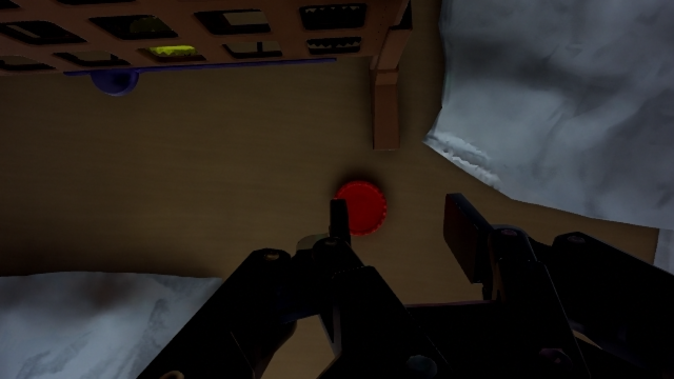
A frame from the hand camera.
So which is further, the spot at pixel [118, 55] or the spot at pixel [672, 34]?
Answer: The spot at pixel [672, 34].
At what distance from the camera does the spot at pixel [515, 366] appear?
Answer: 8.1 centimeters.
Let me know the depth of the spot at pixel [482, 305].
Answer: 10.0 centimeters.
